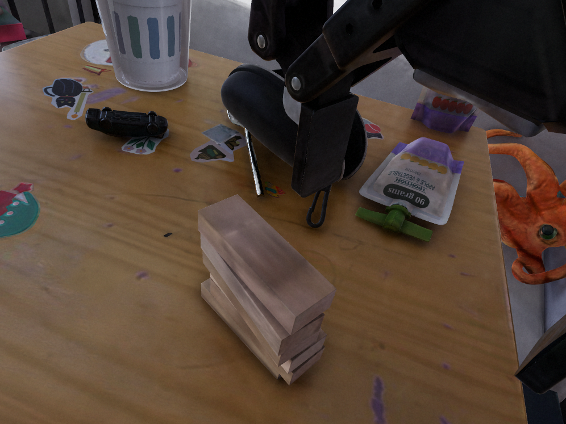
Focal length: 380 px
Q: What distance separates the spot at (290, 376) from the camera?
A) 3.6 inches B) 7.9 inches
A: B) 7.9 inches
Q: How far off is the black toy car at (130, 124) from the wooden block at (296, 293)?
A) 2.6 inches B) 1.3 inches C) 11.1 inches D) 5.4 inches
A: C) 11.1 inches
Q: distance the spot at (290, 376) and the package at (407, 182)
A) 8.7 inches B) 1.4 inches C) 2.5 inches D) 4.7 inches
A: A) 8.7 inches
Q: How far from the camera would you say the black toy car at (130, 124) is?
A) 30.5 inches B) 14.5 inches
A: B) 14.5 inches
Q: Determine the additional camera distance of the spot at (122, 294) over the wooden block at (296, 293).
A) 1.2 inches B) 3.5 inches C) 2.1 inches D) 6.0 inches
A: B) 3.5 inches
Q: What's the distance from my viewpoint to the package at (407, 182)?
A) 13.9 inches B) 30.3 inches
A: A) 13.9 inches
